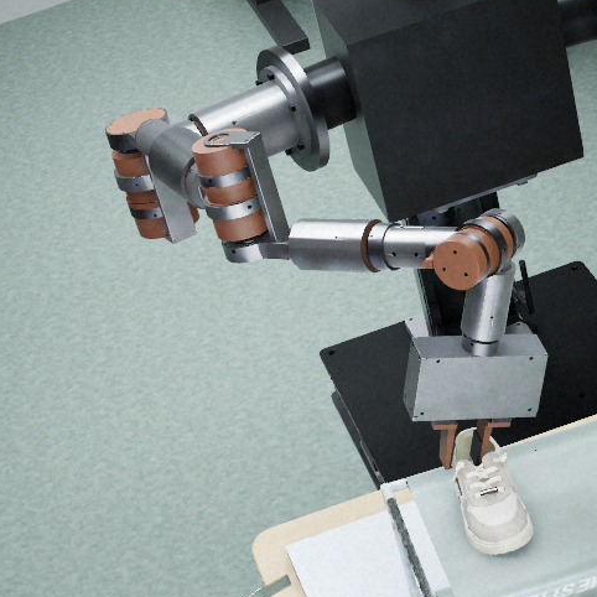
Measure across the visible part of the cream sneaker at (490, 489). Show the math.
True size ≈ 6.5 cm
Edges: (459, 501), (512, 481)
Apparent size = √((512 - 459)² + (501 - 481)²) = 57 px
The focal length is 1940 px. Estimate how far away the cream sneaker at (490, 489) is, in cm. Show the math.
Distance from the camera = focal length · true size / apparent size = 1940 · 6.5 / 57 = 221.2 cm
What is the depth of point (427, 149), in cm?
259.5
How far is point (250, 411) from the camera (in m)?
3.799
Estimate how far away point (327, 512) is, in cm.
260.6
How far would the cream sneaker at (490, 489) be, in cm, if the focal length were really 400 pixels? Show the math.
Distance from the camera = focal length · true size / apparent size = 400 · 6.5 / 57 = 45.6 cm
